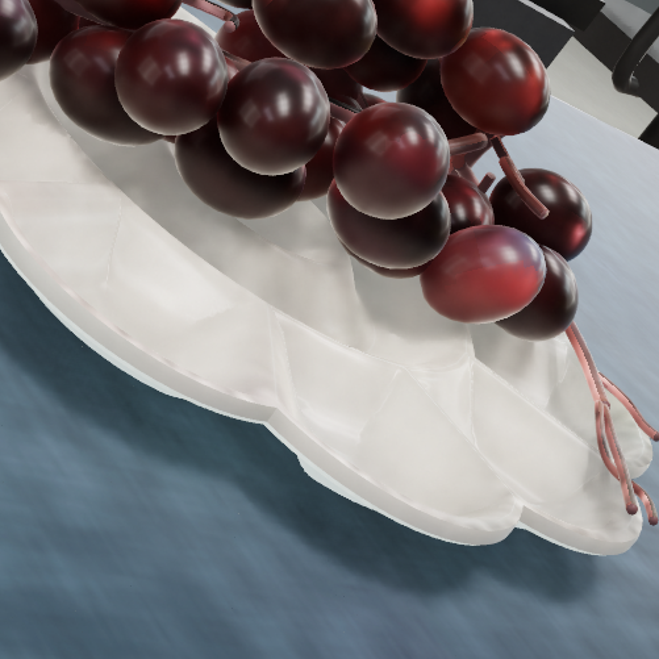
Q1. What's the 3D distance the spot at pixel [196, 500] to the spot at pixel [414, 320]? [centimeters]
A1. 10.4

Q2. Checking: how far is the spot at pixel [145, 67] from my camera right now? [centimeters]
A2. 30.6

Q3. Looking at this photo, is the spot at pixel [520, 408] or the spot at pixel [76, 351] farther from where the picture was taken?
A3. spot at pixel [520, 408]

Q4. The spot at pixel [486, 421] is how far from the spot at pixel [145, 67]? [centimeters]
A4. 9.1

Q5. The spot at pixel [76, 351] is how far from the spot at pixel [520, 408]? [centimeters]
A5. 9.4

